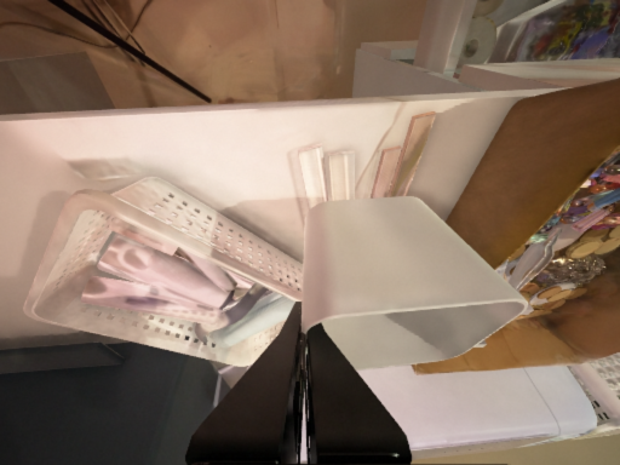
Q1. Work out where to send the fingers, relative to themselves, to reach the white plastic basket located at (90, 216). Answer in a sentence.
A1. Move the gripper 0.133m to the left, 0.043m up and 0.037m forward.

